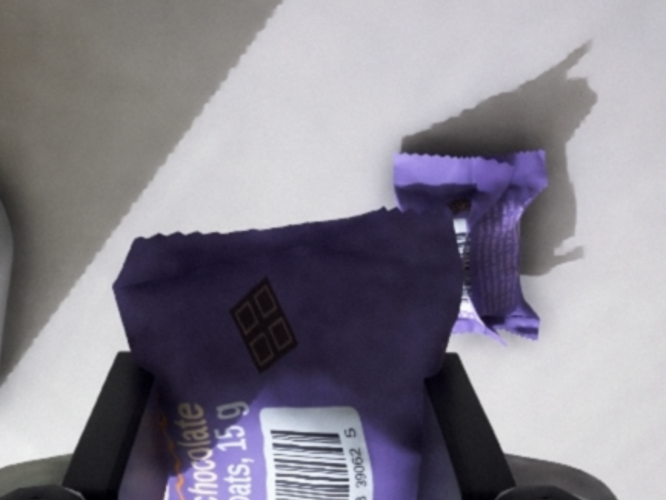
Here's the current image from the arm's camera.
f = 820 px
> Where along the depth axis is the spot at pixel <217, 266>, counting from the camera?
a) 25.2 centimeters
b) 11.7 centimeters
c) 54.3 centimeters
d) 5.5 centimeters
b
> Which is more close to camera, the spot at pixel <380, 260> or the spot at pixel <363, 25>?
a) the spot at pixel <380, 260>
b) the spot at pixel <363, 25>
a
> Could you check which is nearer to the camera, the spot at pixel <563, 39> or the spot at pixel <392, 400>?
a) the spot at pixel <392, 400>
b) the spot at pixel <563, 39>
a
> Farther one, the spot at pixel <242, 328> or the spot at pixel <577, 203>?
a) the spot at pixel <577, 203>
b) the spot at pixel <242, 328>
a
> So how far is the spot at pixel <217, 266> from the spot at pixel <380, 260>?
a) 4.6 centimeters
b) 2.4 centimeters
c) 1.2 centimeters
d) 0.6 centimeters
b
